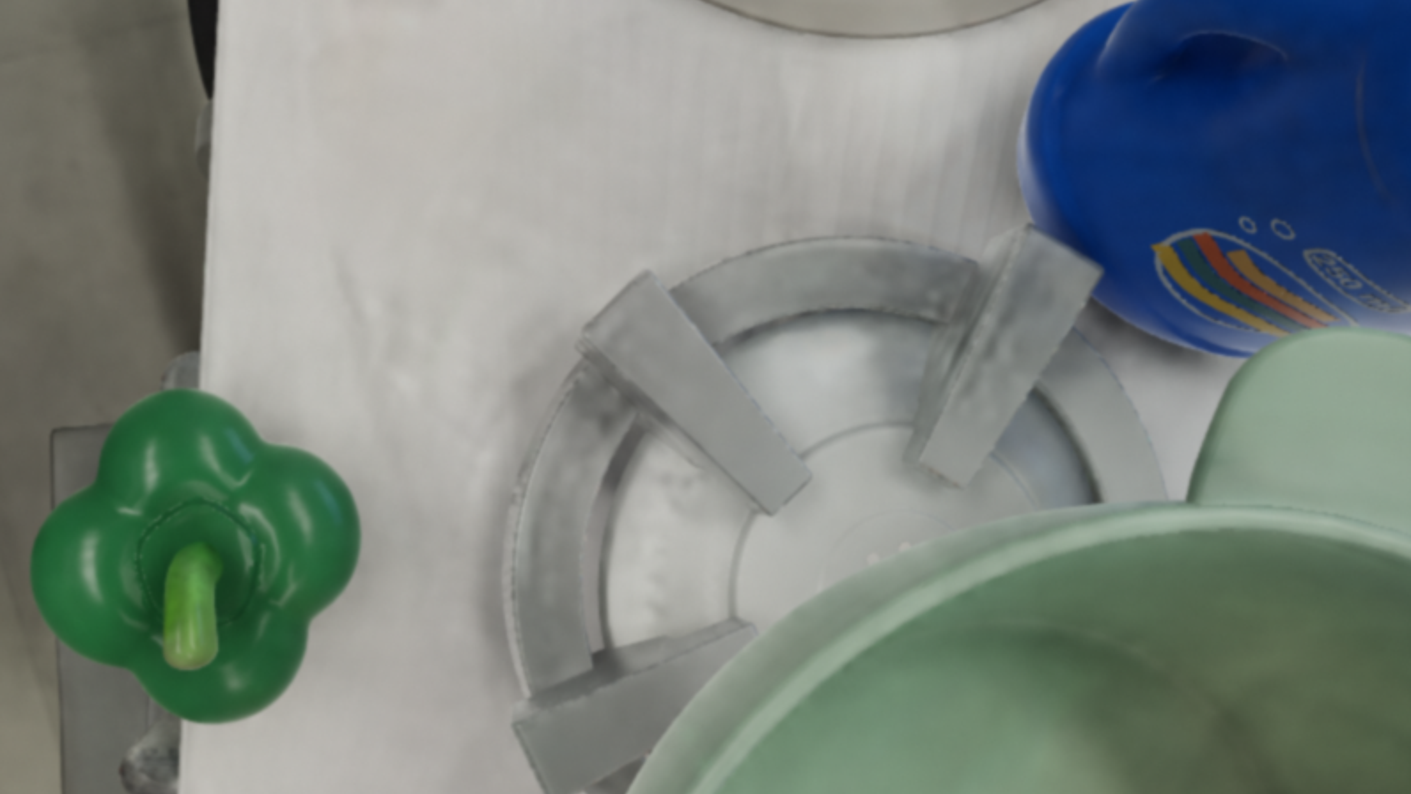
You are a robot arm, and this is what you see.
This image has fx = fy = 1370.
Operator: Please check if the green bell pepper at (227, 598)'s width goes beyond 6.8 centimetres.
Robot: no
